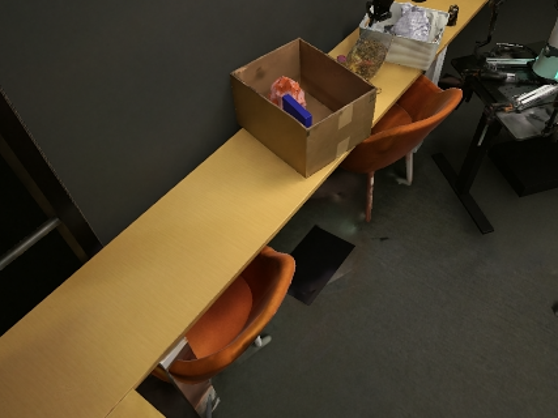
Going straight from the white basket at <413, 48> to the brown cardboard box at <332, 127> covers seventy-seven centimetres.
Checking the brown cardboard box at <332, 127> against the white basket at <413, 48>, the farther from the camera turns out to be the white basket.
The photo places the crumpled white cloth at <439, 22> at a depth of two hundred seventeen centimetres.
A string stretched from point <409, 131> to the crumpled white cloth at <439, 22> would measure sixty-four centimetres.
